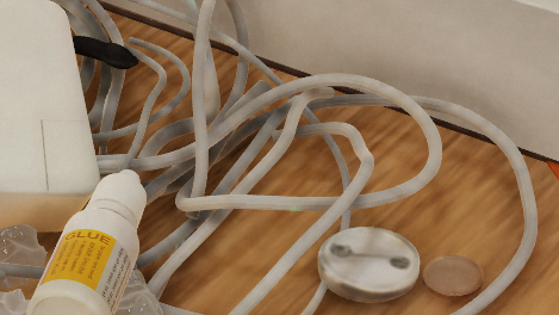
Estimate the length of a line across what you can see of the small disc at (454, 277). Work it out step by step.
Physical size ≈ 1.9 cm
Opposite edges: (423, 277), (483, 277)
Size in the image = 483 − 423 = 60 px
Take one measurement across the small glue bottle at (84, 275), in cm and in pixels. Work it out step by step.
Physical size ≈ 2.3 cm
Opposite edges: (50, 260), (122, 293)
Size in the image = √((122 − 50)² + (293 − 260)²) = 79 px
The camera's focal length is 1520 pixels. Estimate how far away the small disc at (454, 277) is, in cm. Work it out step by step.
Distance from the camera = focal length × physical size / size in the image = 1520 × 1.9 / 60 = 48.1 cm
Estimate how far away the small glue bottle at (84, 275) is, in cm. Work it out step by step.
Distance from the camera = focal length × physical size / size in the image = 1520 × 2.3 / 79 = 44.3 cm
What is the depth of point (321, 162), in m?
0.519
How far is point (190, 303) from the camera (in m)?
0.470
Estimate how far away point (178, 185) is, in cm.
50.0
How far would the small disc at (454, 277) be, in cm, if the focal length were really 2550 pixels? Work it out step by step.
Distance from the camera = focal length × physical size / size in the image = 2550 × 1.9 / 60 = 80.8 cm
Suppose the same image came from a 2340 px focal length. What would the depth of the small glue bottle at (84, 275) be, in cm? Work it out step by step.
Distance from the camera = focal length × physical size / size in the image = 2340 × 2.3 / 79 = 68.1 cm
